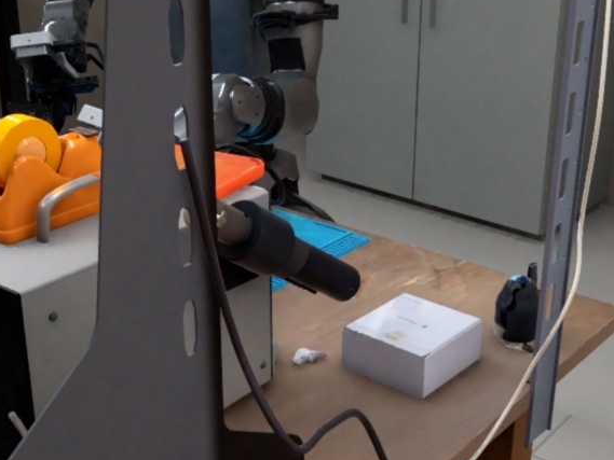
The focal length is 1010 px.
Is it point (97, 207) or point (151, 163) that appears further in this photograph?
point (97, 207)

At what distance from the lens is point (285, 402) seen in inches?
31.42

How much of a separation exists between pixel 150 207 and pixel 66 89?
0.826m

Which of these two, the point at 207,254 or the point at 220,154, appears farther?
the point at 220,154

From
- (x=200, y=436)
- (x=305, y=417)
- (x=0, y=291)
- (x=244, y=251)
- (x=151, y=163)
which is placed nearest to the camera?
(x=151, y=163)

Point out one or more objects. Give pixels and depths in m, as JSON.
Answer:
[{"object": "white box", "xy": [397, 340], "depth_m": 0.810}, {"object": "black heat gun", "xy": [246, 226], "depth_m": 0.676}]

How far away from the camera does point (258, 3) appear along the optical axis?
47.08 inches

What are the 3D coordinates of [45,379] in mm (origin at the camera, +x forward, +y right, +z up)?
(623, -160, -92)

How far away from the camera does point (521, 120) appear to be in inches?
112.44

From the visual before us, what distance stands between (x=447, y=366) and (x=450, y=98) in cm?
225.7

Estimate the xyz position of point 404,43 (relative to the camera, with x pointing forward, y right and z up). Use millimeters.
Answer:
(3050, 293, 563)

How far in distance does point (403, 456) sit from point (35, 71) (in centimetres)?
76.1

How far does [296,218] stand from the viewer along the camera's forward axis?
116.0 cm

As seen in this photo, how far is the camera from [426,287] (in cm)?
99.5

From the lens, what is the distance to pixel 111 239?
0.472 metres

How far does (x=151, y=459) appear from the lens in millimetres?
532

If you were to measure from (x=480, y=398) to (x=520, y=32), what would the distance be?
7.010ft

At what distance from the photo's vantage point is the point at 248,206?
2.257ft
